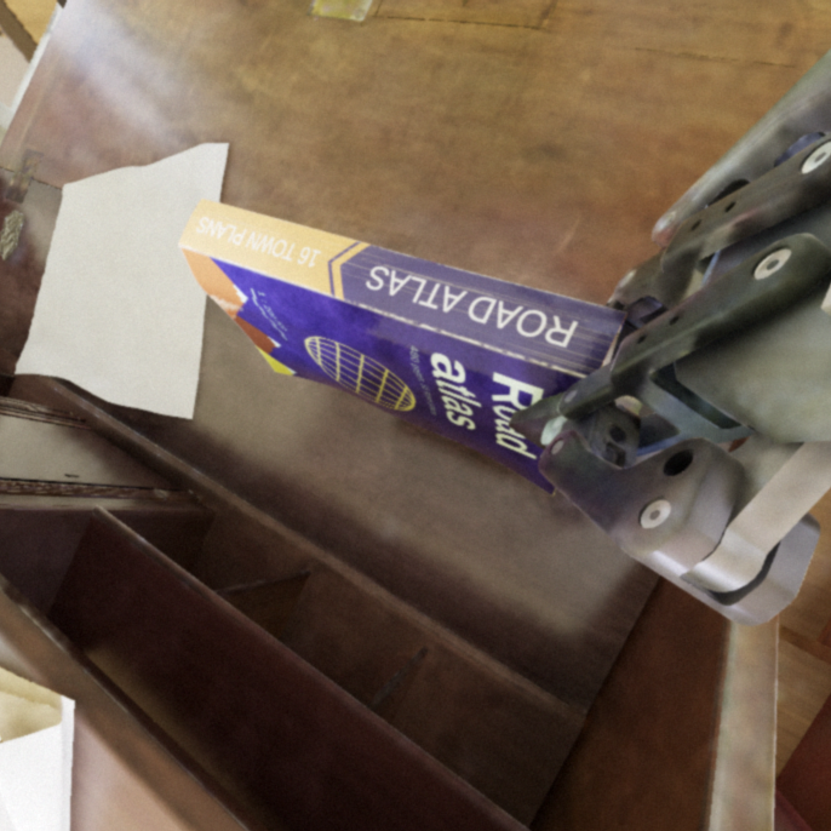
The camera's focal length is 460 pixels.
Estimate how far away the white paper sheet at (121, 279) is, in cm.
54.8
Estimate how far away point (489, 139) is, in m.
0.402
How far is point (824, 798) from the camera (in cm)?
79.1
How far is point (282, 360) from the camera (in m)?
0.278
